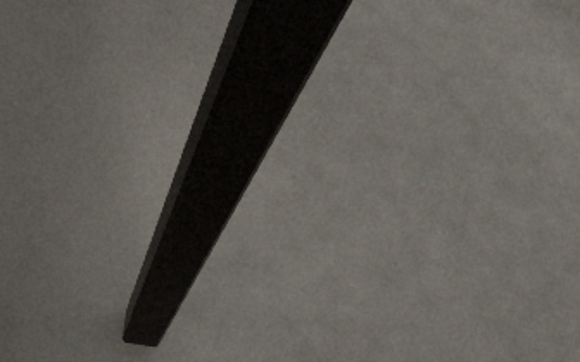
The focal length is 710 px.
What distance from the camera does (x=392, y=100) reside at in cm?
91.1

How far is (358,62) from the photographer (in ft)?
3.032

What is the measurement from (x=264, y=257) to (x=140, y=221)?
0.136m

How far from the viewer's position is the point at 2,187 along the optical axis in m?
0.692

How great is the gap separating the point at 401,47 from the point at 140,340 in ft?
1.720

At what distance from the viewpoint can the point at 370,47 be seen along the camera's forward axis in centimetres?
94.3

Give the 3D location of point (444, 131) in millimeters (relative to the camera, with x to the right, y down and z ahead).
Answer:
(180, -56, 912)

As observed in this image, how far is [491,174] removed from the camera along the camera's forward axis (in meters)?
0.901

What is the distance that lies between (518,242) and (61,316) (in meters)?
0.523

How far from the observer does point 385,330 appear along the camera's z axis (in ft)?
2.472

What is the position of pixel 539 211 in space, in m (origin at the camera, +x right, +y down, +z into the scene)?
(0.285, 0.039, 0.896)

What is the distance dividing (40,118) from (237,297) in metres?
0.287

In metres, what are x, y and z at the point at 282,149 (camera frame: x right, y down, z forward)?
(-0.012, -0.035, 0.825)

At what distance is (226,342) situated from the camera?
0.690 meters

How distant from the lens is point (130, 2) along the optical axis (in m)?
0.860

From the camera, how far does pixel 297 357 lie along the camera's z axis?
706mm
